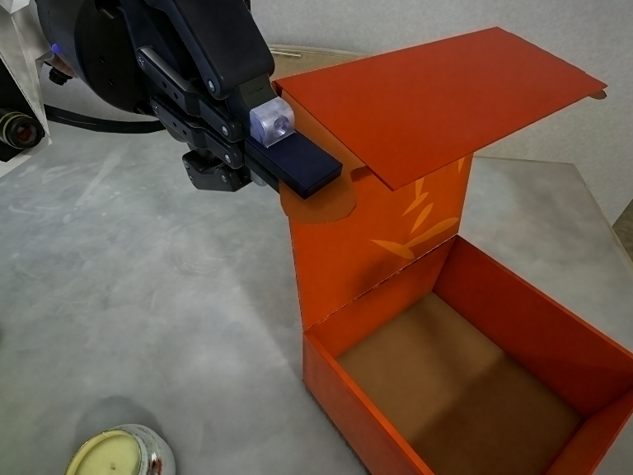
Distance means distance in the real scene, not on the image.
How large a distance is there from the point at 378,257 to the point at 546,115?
0.162 meters

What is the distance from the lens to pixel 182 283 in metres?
0.472

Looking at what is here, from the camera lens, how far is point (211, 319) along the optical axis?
1.428ft

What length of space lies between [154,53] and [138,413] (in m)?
0.348

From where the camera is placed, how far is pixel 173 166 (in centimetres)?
65.1

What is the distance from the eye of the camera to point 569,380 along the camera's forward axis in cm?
35.9

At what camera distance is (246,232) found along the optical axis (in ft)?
1.761

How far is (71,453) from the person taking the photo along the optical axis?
13.13 inches

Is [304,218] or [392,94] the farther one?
[392,94]

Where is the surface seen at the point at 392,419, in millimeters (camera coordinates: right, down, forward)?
(73, 175, 349)

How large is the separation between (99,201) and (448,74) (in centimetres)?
57.2

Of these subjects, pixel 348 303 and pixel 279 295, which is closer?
pixel 348 303

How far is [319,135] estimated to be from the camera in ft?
0.546

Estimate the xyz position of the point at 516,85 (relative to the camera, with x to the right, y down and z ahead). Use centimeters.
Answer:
(12.4, -9.5, 22.8)

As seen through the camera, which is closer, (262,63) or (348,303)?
(262,63)

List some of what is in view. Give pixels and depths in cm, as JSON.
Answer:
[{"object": "orange box", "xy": [415, 129], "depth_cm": 18.1}]

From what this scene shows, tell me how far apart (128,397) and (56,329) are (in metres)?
0.141

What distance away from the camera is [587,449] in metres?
0.286
